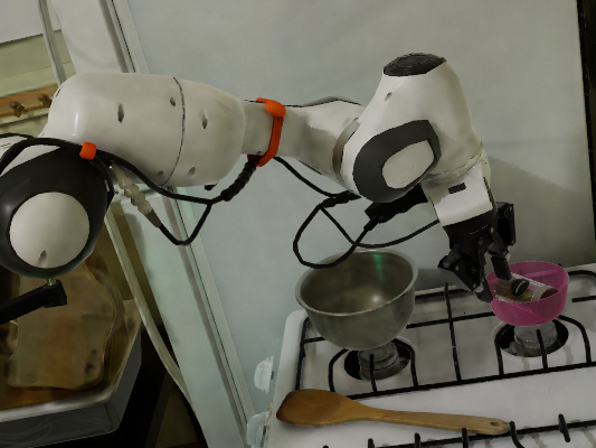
> Does the burner grate seen at 416,388 or point 75,441 sit farther from the camera?
point 75,441
> Do you think point 348,156 or the steel mixing bowl seen at 370,287 is closer to the camera?
point 348,156
> Quick one: depth of the wooden spatula seen at 315,411 in centimeters?
approximately 120 centimeters
> How much distance separates the camera from point 447,269 in centimeters?
approximately 110 centimeters
